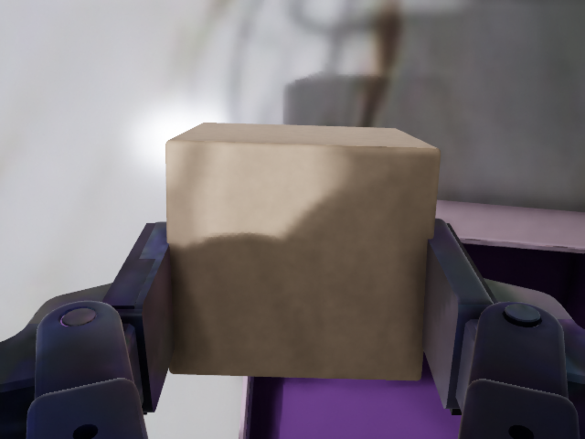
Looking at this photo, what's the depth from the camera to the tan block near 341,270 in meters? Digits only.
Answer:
0.119
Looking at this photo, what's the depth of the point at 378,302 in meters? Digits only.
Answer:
0.120
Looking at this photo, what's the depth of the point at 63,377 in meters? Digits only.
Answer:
0.075
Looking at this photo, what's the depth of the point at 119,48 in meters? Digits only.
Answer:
0.248
